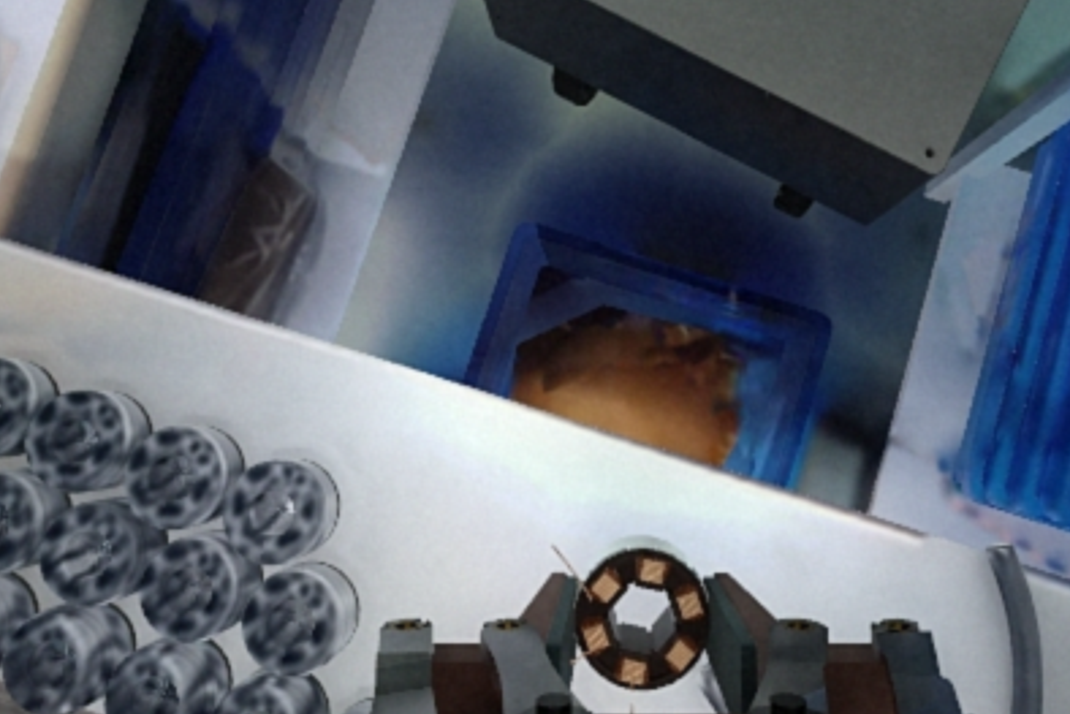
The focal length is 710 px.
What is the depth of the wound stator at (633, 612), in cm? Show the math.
Actual size ≈ 3.4 cm
Opposite edges: (576, 621), (708, 602)
Apparent size = √((708 - 576)² + (621 - 602)²) = 133 px
Depth = focal length · actual size / apparent size = 710 · 3.4 / 133 = 18.2 cm
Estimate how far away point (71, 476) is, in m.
0.239
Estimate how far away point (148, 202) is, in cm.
68.8
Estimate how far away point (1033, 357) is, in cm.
83.1
